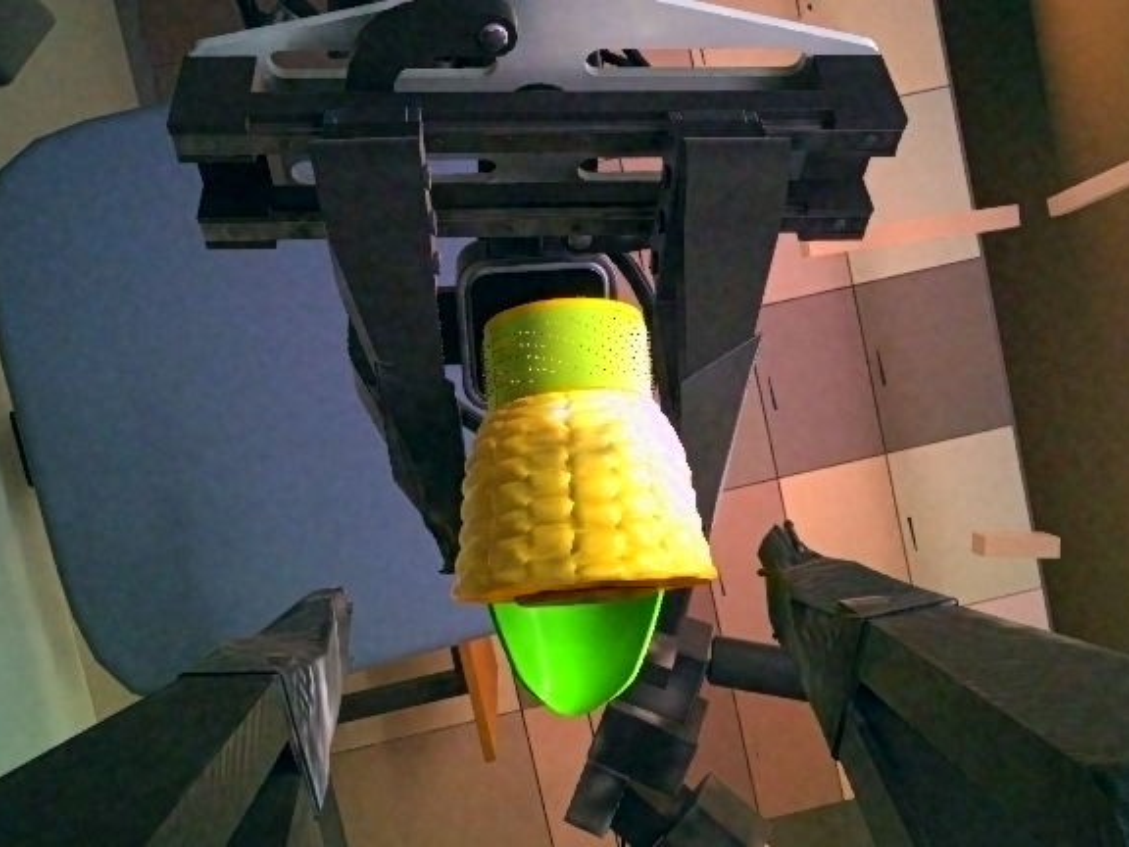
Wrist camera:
check: width of the yellow corn at (590,506) < 3 in?
Answer:
Yes.
Need the yellow corn at (590,506)'s length. Measure in inches.
Answer:
1.7 in.
